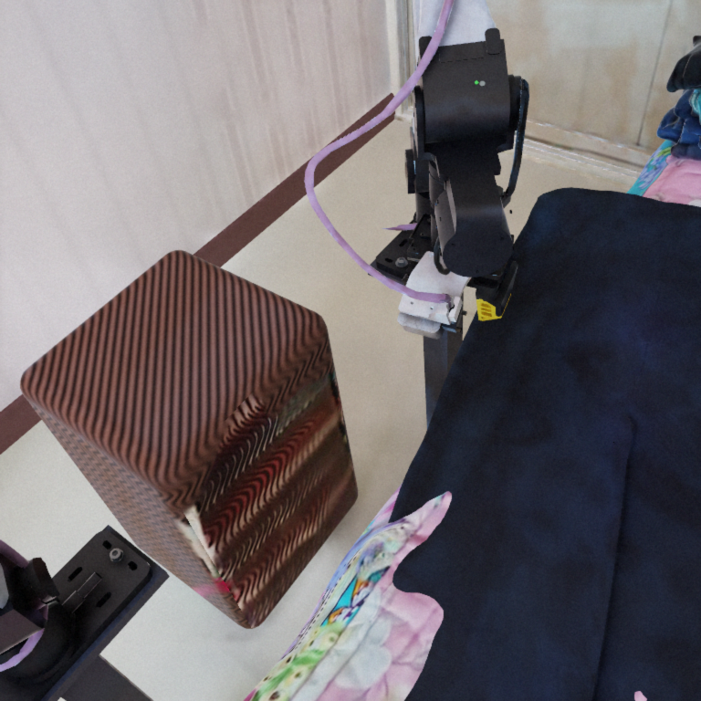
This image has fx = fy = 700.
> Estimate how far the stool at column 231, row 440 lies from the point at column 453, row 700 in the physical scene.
The actual distance between the point at column 453, row 700 and the stool at column 231, row 440 is close to 36.7cm.
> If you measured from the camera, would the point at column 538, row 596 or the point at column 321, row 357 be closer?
Between the point at column 538, row 596 and the point at column 321, row 357, the one more in the foreground is the point at column 538, row 596.
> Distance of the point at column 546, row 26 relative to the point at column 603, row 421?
The distance separating the point at column 603, row 421 and the point at column 546, row 26 is roughly 124.3cm.
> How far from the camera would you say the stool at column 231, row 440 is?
The stool at column 231, row 440 appears at a camera distance of 77.7cm.
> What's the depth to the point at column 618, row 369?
Looking through the camera, the point at column 618, row 369 is about 70.7cm away.
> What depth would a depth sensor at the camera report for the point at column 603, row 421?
The range from the camera to the point at column 603, row 421 is 66.5cm.
